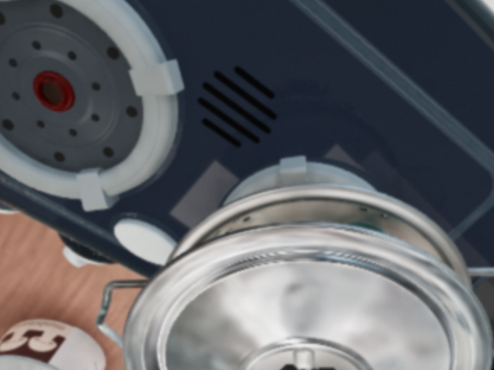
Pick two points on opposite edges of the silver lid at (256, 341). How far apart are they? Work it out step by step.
Physical size ≈ 9.5 cm
Edge pixels: (122, 340), (493, 343)
Size in pixels = √((493 - 122)² + (343 - 340)²) = 371 px
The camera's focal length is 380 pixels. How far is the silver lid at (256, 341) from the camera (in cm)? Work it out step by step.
Depth = focal length · physical size / size in pixels = 380 · 9.5 / 371 = 9.7 cm
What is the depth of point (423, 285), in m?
0.089
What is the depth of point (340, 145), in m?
0.141
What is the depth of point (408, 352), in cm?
9.7
